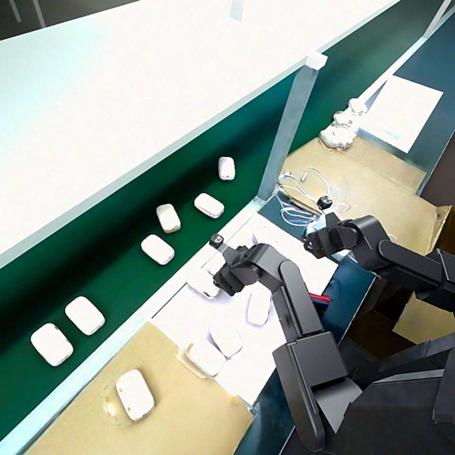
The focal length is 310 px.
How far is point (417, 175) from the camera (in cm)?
125.8
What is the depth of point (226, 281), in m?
0.73
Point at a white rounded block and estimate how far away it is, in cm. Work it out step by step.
Position in the image: (258, 298)
Edges: (256, 322), (263, 289)
Size in the image = √((263 − 256)² + (322 − 289)²) = 34 px
Actual size ≈ 9.2 cm
Distance = focal length × actual size ÷ size in the image = 310 × 9.2 ÷ 34 = 83.9 cm
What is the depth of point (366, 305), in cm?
148.4
